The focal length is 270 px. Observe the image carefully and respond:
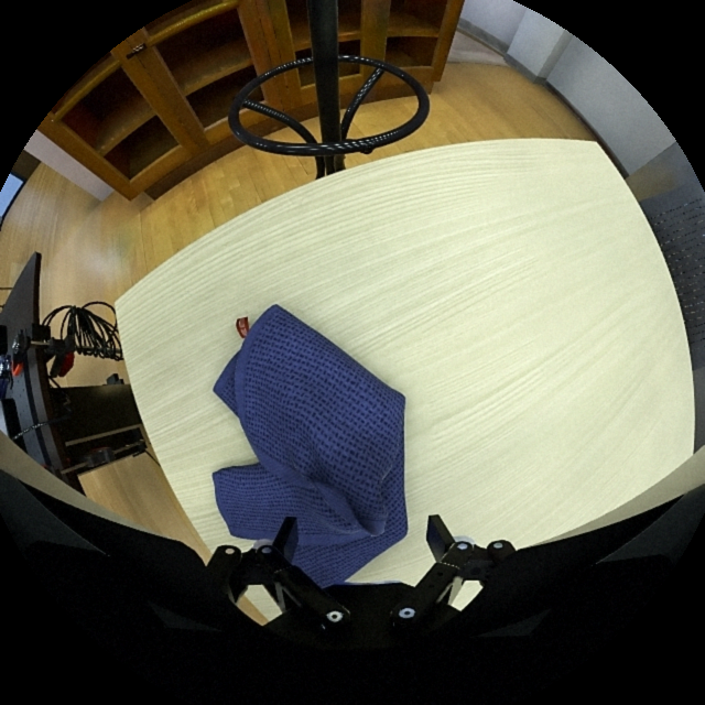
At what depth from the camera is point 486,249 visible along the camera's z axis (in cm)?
23.8

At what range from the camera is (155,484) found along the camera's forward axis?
0.909 meters

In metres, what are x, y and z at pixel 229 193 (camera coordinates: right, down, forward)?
(-0.561, -0.727, 0.979)

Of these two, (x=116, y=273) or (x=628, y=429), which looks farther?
(x=116, y=273)

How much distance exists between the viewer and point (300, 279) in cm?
23.7

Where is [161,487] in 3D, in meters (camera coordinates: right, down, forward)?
(-0.891, 0.629, 0.908)

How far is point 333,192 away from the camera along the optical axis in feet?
0.798

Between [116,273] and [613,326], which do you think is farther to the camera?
[116,273]

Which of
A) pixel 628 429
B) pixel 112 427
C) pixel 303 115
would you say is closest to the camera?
pixel 628 429

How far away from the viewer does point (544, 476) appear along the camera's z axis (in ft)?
0.728

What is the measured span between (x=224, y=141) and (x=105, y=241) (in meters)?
0.908

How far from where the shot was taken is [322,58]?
0.203 metres

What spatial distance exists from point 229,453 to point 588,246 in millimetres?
500

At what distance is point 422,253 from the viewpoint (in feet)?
0.781

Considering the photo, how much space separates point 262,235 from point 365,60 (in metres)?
0.448

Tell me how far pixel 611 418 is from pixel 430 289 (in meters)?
0.306

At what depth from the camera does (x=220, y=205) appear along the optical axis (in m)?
0.976
